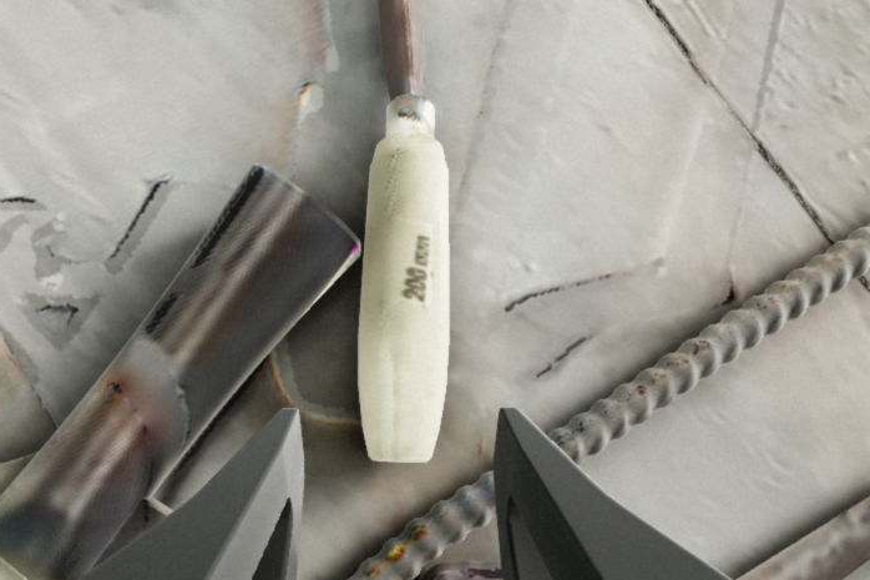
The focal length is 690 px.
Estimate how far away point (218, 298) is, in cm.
15.8
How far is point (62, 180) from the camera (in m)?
0.189
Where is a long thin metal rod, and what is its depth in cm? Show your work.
Location: (775, 307)
Endpoints: (706, 326), (730, 362)
Span in the image = sqrt((730 - 706)^2 + (362 - 326)^2) = 43 px
Physical span ≈ 1.1 cm
Depth = focal length * physical span / span in the image = 690 * 1.1 / 43 = 17.7 cm
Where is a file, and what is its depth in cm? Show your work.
Location: (395, 240)
Endpoints: (365, 231), (448, 231)
Span in the image = 448 - 365 = 83 px
Physical span ≈ 2.1 cm
Depth = focal length * physical span / span in the image = 690 * 2.1 / 83 = 17.5 cm
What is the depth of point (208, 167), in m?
0.190
